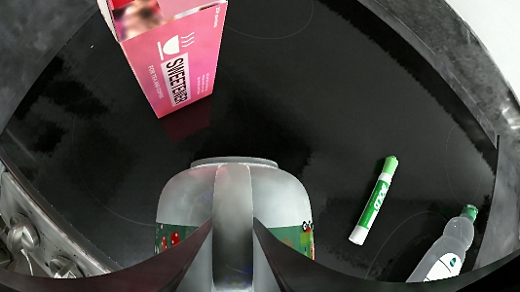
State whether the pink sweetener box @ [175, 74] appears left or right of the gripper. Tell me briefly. From what I can see, left.
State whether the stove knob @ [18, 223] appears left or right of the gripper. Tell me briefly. From what I can see, left.
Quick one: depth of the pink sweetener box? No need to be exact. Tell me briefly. The pink sweetener box sits about 19 cm away.
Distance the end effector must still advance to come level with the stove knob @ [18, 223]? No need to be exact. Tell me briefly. Looks like 3 cm.
